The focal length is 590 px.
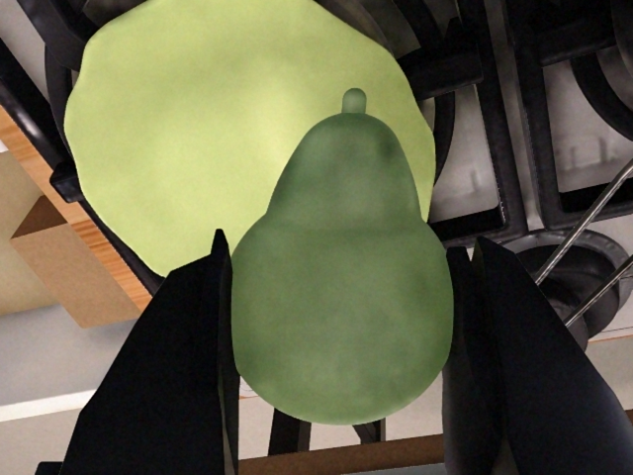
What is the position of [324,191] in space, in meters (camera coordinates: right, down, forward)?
(0.001, -0.007, 0.088)

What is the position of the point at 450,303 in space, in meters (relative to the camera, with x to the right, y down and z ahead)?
(0.022, 0.011, 0.095)

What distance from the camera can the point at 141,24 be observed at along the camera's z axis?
135 millimetres

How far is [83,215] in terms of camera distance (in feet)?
0.738

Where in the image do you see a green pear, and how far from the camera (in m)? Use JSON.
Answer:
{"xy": [314, 261], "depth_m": 0.087}

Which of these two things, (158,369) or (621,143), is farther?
(621,143)

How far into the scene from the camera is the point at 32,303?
1.330 ft

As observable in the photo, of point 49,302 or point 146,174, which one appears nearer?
point 146,174

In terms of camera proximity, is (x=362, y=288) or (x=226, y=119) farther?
(x=226, y=119)

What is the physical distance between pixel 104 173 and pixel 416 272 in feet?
0.349

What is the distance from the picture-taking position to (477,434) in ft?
0.246

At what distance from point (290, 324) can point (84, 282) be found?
266mm

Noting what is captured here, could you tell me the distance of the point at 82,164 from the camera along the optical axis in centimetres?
16.0

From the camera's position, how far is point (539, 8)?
14.4 centimetres

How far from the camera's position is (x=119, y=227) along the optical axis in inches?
6.78

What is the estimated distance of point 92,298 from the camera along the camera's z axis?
1.079 feet

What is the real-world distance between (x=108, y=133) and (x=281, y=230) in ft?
0.281
